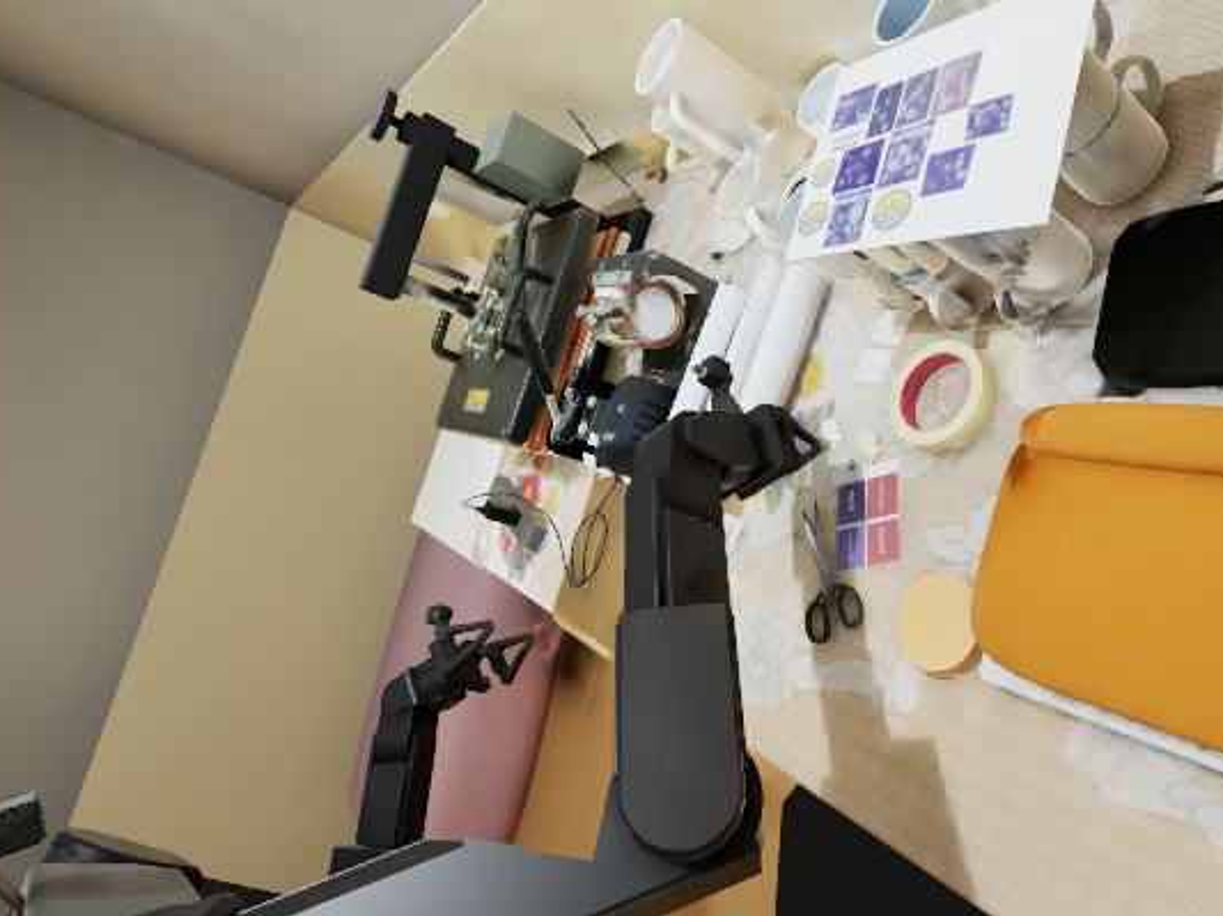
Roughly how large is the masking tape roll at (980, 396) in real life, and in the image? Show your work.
Real size ≈ 10.6 cm
Edge pixels: (918, 447), (968, 346)
Size in the image = sqrt((968 - 918)^2 + (447 - 346)^2) = 113 px
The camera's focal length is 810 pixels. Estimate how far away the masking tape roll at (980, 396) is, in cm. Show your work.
Distance from the camera = focal length * real size / size in the image = 810 * 10.6 / 113 = 76.0 cm
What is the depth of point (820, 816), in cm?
140.4
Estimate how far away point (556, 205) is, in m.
1.422
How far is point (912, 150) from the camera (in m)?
0.693
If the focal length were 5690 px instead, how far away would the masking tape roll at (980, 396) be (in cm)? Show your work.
Distance from the camera = focal length * real size / size in the image = 5690 * 10.6 / 113 = 533.8 cm
